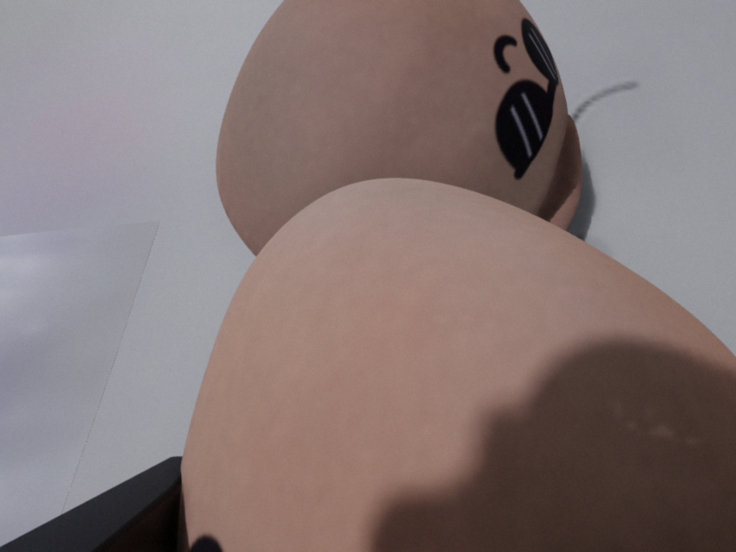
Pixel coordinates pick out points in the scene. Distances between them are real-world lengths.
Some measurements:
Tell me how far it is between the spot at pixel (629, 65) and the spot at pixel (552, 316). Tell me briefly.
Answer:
~9 in
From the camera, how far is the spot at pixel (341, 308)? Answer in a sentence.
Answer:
It's 3 in away.
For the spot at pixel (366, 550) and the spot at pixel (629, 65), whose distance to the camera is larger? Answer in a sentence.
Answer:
That would be the spot at pixel (629, 65).
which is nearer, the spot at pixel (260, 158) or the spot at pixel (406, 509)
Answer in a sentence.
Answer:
I'd say the spot at pixel (406, 509).
